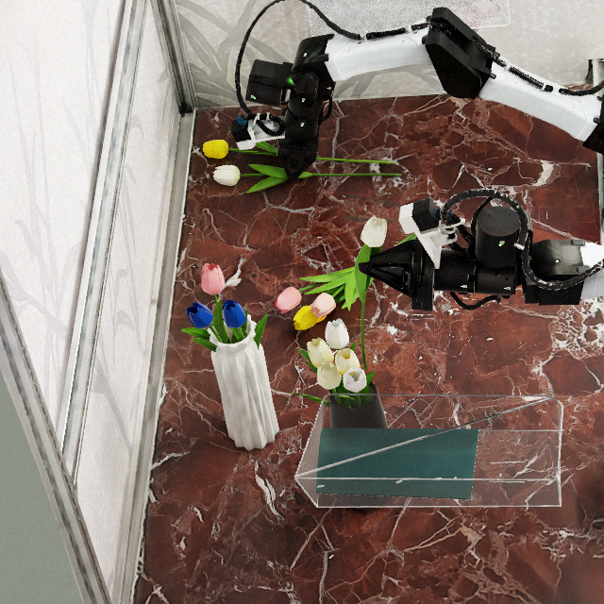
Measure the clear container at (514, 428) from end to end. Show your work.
Real span ≈ 33.5 cm
Edges: (303, 450), (560, 450)
Span in the image = 560 − 303 = 257 px
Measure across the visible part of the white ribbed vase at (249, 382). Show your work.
Real span ≈ 7.8 cm
Edges: (219, 389), (268, 378)
Span in the image = √((268 − 219)² + (389 − 378)²) = 50 px
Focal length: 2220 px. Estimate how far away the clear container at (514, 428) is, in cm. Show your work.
Depth = focal length × real span / span in the image = 2220 × 33.5 / 257 = 289.4 cm
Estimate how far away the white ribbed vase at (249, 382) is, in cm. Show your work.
Depth = focal length × real span / span in the image = 2220 × 7.8 / 50 = 346.3 cm
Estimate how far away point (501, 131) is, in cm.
382.3
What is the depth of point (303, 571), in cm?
326.6
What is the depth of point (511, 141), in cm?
380.2
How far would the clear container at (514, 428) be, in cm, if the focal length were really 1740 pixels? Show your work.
Depth = focal length × real span / span in the image = 1740 × 33.5 / 257 = 226.8 cm
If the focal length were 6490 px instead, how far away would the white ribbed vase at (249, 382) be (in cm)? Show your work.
Depth = focal length × real span / span in the image = 6490 × 7.8 / 50 = 1012.4 cm
